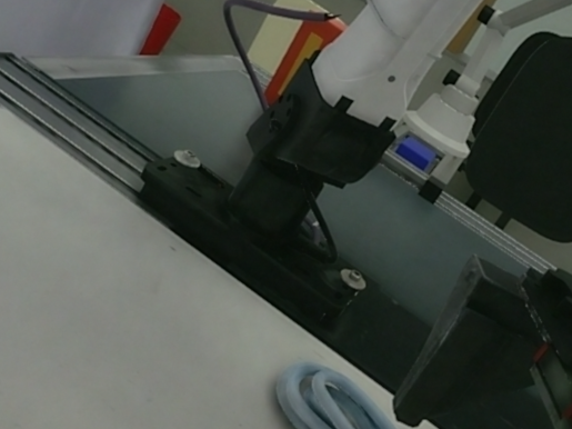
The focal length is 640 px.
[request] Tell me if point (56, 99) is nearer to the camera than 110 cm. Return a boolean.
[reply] true
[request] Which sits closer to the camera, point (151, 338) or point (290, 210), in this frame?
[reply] point (151, 338)
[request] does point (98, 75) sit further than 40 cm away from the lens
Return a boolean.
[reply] true
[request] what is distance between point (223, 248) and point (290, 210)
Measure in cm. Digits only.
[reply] 6.3
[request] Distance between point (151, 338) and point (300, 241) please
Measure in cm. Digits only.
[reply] 15.8
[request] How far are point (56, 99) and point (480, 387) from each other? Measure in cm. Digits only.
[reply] 48.1
